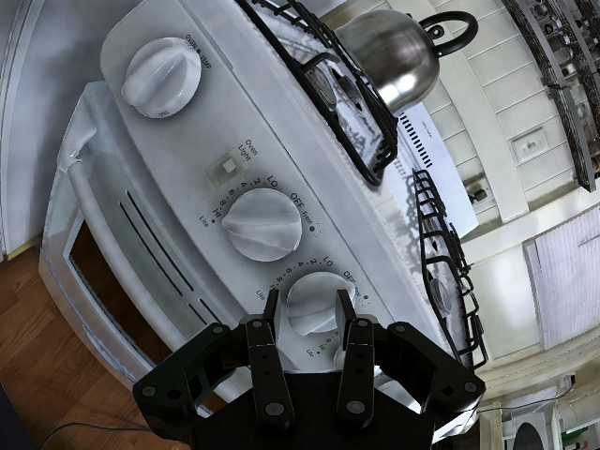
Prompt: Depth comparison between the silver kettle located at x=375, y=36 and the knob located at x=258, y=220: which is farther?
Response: Between the silver kettle located at x=375, y=36 and the knob located at x=258, y=220, the object deeper in the scene is the silver kettle.

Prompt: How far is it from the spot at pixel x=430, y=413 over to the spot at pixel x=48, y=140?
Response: As the crow flies, the spot at pixel x=430, y=413 to the spot at pixel x=48, y=140 is 59.8 cm.

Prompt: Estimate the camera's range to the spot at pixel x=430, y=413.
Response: Measured from the camera, the spot at pixel x=430, y=413 is 8.1 cm away.

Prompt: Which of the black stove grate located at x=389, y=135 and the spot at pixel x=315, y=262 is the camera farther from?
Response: Between the spot at pixel x=315, y=262 and the black stove grate located at x=389, y=135, the one that lies farther from the camera is the black stove grate located at x=389, y=135.

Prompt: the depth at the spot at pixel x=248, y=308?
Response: From the look of it, the spot at pixel x=248, y=308 is 21.7 cm from the camera.

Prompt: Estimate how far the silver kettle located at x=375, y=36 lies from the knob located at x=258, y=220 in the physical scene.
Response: The actual distance between the knob located at x=258, y=220 and the silver kettle located at x=375, y=36 is close to 34.4 cm.

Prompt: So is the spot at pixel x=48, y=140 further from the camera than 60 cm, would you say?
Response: no

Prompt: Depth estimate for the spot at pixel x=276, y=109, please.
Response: The distance between the lens and the spot at pixel x=276, y=109 is 18.0 cm.

